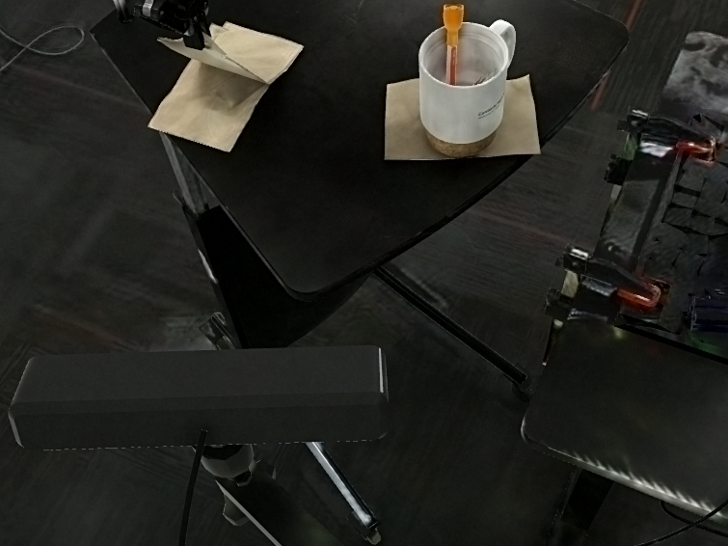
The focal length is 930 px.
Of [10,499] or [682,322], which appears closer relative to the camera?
[682,322]

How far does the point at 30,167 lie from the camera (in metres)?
2.32

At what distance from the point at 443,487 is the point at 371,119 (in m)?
0.99

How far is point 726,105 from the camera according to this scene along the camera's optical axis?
1116 millimetres

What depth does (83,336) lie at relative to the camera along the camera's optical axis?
204.9 centimetres

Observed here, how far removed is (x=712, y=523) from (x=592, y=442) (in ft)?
3.30

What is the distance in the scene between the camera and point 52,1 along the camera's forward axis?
8.687 ft

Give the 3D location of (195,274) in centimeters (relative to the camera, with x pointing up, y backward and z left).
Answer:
(-0.3, -212.1, 38.7)

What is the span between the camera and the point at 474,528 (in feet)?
5.82

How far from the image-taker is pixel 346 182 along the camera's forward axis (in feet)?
3.26

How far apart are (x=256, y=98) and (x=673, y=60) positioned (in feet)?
5.40

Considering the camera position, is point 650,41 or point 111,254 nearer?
point 111,254

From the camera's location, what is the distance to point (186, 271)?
212.7cm

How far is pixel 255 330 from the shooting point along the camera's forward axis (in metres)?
1.73

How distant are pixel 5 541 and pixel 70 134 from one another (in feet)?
3.45

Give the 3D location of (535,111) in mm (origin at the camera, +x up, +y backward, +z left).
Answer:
(176, -1028, -187)
